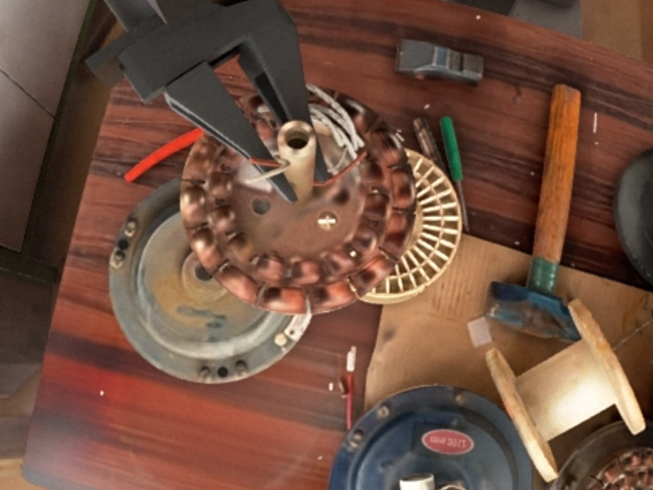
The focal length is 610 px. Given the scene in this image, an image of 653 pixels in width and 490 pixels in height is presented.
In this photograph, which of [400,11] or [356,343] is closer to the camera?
[356,343]

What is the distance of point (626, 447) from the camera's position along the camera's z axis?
0.484 m

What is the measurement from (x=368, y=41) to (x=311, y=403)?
0.371 m

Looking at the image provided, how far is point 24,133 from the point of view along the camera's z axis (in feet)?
3.508

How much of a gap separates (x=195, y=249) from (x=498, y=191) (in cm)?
37.2

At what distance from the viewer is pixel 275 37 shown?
0.245 meters

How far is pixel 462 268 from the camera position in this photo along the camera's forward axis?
57.3cm

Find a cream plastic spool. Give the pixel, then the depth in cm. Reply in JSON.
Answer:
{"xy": [556, 408], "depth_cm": 45.8}

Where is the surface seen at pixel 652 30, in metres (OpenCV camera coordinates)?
(0.924, -0.609, 1.494)

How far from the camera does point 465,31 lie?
0.628m

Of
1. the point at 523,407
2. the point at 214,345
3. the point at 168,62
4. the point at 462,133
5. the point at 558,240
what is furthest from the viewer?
the point at 462,133

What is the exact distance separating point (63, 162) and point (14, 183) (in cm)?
32.4

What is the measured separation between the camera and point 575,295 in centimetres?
57.3

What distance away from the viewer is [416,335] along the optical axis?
56.0 centimetres

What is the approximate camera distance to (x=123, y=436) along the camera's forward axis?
0.541 metres

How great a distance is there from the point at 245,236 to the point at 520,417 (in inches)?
10.22

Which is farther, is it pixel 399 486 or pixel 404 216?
pixel 399 486

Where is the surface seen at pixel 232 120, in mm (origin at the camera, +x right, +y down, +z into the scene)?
(-38, -52, 250)
